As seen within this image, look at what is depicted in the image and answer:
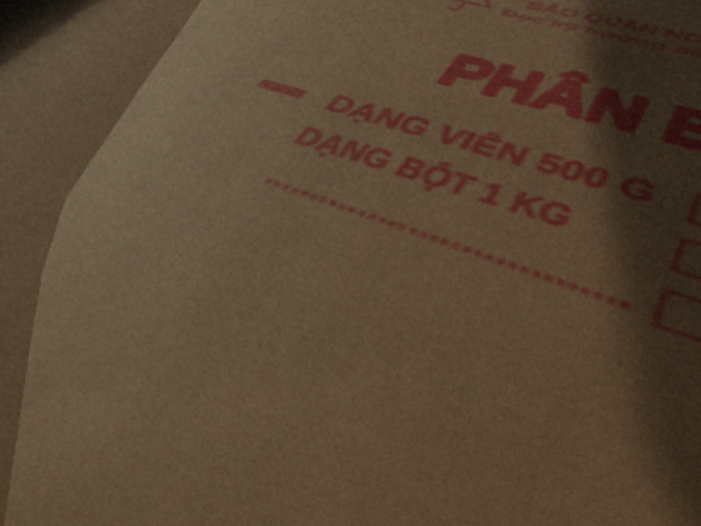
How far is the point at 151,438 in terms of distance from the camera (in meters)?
0.116

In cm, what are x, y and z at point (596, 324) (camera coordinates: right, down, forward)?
(3.3, 0.8, 13.8)

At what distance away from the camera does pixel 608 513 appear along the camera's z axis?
4.56 inches

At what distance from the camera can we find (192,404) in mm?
120

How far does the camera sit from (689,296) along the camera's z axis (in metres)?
0.143

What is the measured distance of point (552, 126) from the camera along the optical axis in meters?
0.173

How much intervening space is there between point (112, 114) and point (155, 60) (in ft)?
0.072

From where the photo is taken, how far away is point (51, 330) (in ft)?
0.419

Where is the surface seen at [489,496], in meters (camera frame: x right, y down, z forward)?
(0.015, 0.027, 0.116)

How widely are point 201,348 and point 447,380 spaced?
0.109 feet

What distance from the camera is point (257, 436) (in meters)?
0.118

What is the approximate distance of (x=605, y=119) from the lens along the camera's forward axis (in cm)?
17.6

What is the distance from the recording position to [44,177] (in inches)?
6.02

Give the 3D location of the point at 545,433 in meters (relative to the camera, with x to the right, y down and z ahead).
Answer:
(0.023, 0.020, 0.123)
